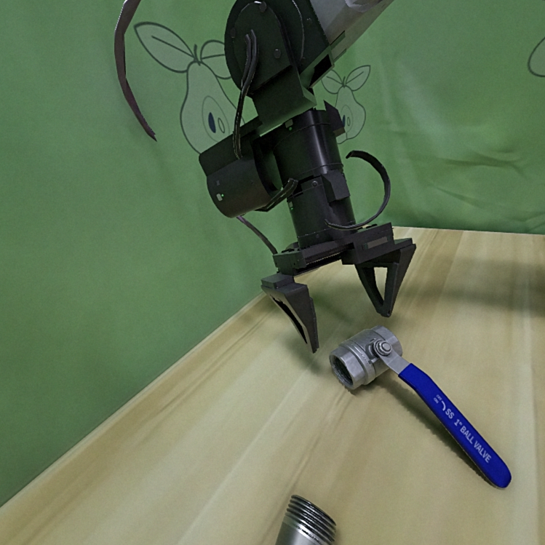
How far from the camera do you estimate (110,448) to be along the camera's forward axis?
8.50 inches

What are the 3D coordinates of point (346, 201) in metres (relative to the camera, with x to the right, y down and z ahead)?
(0.064, -0.061, 0.192)

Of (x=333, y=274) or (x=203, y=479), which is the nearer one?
(x=203, y=479)

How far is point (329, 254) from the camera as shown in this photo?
189 mm

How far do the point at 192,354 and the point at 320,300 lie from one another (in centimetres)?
20.5

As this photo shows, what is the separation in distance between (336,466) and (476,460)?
0.094m

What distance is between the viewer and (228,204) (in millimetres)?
226

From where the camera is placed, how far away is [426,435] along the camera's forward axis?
0.580ft

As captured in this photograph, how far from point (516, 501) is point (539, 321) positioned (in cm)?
19.3

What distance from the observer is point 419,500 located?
14.8 centimetres

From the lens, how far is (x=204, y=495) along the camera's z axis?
172mm

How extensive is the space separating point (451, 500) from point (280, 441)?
0.122 metres

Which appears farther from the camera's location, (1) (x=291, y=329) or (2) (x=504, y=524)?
(1) (x=291, y=329)

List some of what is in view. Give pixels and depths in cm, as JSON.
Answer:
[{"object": "silver ball valve", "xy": [355, 353], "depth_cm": 20.5}]

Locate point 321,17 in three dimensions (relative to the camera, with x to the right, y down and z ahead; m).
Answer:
(0.030, -0.157, 0.138)

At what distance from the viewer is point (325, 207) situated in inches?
7.31

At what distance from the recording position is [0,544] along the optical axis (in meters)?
0.170

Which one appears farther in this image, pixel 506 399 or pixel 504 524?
pixel 506 399
